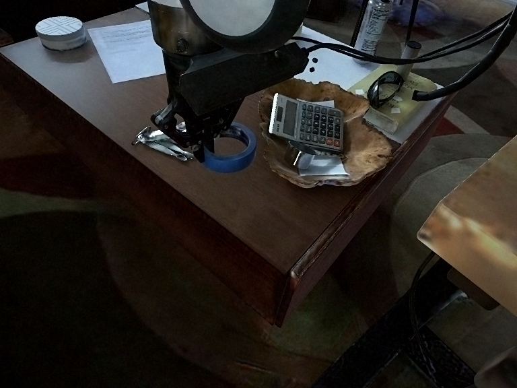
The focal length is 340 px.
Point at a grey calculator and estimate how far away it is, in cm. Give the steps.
Location: (297, 118)
Endpoints: (271, 114), (343, 132)
Span in pixels = sqrt((343 - 271)^2 + (132 - 114)^2) = 74 px
Actual span: about 14.3 cm
Distance from the camera = focal length * actual span / span in pixels = 340 * 14.3 / 74 = 65.7 cm
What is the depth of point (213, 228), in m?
0.561
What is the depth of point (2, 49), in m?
0.813
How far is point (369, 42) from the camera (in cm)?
85.4
